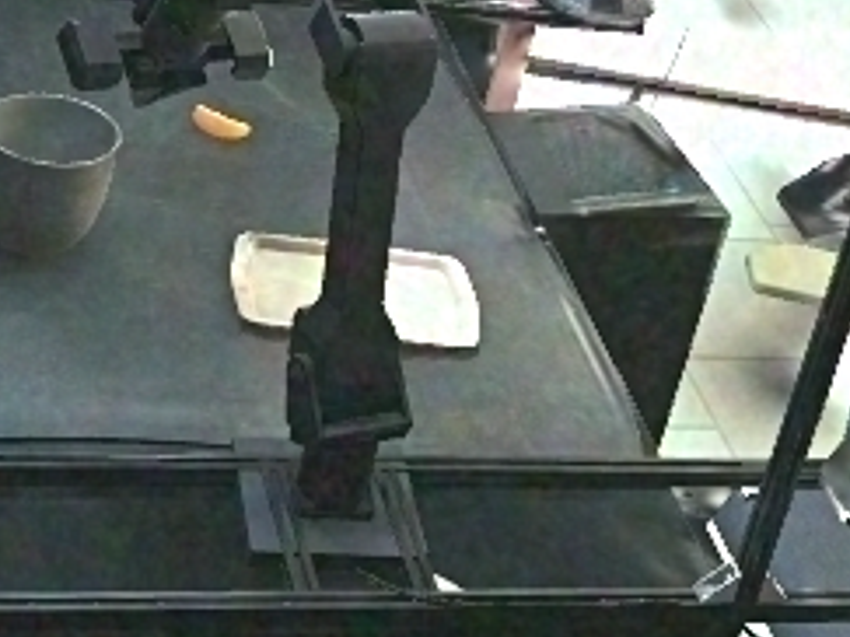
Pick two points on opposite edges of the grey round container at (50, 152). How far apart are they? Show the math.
Actual span ~ 15.0 cm
Edge pixels: (48, 94), (48, 254)
Span in pixels = 254 - 94 = 160 px
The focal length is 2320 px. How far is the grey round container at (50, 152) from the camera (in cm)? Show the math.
Distance from the camera = focal length * actual span / span in pixels = 2320 * 15.0 / 160 = 217.5 cm
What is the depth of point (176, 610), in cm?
168.7
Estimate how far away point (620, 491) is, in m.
1.978
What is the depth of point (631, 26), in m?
2.773
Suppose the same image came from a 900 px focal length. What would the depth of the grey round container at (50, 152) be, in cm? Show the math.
Distance from the camera = focal length * actual span / span in pixels = 900 * 15.0 / 160 = 84.4 cm
